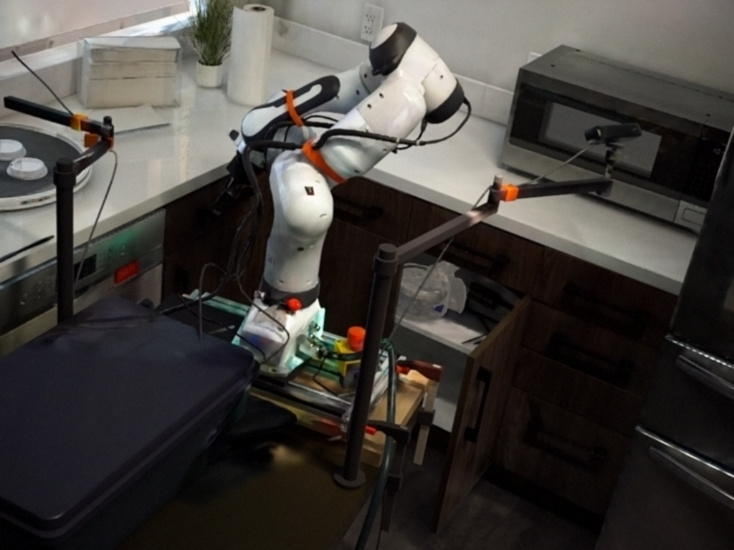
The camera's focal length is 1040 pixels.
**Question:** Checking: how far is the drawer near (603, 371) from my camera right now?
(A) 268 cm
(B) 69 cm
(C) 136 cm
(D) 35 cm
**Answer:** (A) 268 cm

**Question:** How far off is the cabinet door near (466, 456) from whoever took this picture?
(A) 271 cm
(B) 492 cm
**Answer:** (A) 271 cm

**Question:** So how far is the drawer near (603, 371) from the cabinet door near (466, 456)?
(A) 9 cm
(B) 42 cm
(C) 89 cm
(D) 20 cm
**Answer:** (B) 42 cm

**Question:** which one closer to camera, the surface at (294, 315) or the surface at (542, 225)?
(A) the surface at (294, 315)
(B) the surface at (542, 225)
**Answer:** (A) the surface at (294, 315)

